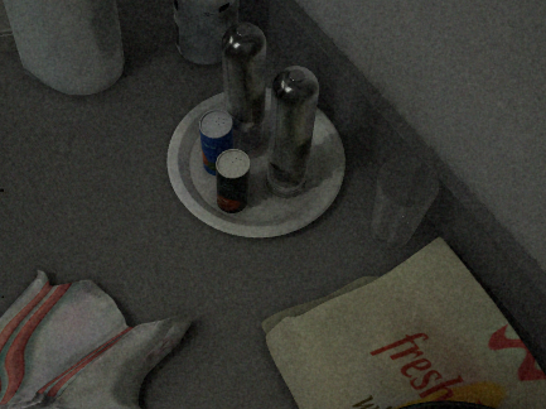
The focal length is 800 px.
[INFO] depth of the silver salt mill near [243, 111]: 96.1cm
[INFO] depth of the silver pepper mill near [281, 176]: 97.8cm
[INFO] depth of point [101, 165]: 104.1cm
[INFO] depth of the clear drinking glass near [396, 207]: 89.6cm
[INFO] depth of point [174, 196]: 102.4cm
